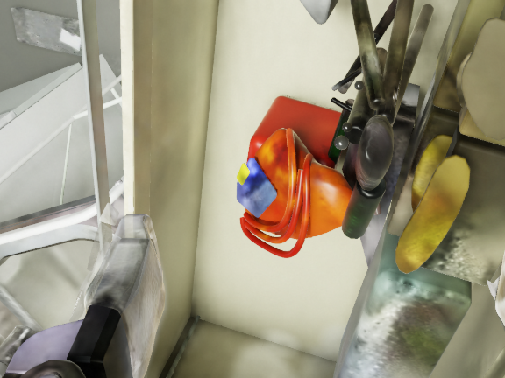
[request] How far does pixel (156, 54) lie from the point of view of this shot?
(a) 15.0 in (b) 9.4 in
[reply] a
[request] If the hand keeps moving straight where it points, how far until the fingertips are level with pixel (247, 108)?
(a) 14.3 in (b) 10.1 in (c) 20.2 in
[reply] a
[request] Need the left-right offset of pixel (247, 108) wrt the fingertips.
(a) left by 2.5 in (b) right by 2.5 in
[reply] a
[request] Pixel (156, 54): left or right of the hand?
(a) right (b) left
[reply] b
